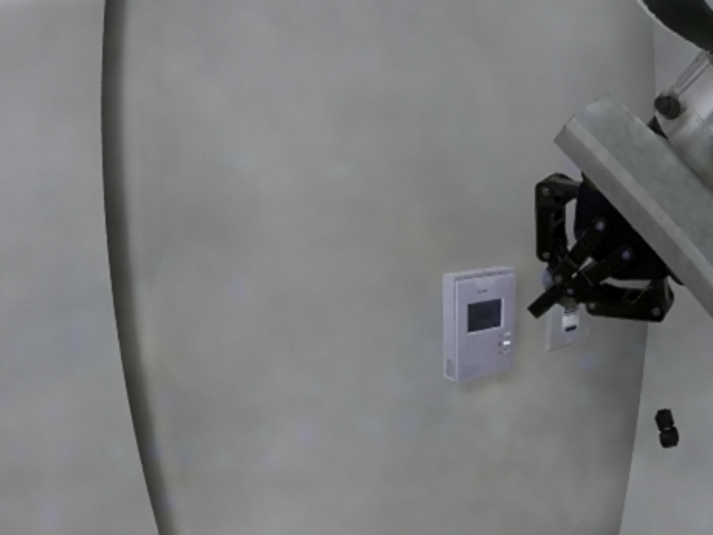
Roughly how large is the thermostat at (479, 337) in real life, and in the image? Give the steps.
Actual size: about 11.6 cm
Opposite edges: (479, 270), (479, 376)
Size in the image = 376 - 270 = 106 px
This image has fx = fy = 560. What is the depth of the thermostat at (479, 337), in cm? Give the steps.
Distance from the camera = focal length * actual size / size in the image = 560 * 11.6 / 106 = 61.3 cm
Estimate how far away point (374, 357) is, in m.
0.561
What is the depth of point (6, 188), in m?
0.337
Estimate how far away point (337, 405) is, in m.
0.549
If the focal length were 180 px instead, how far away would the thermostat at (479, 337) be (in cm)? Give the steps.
Distance from the camera = focal length * actual size / size in the image = 180 * 11.6 / 106 = 19.7 cm
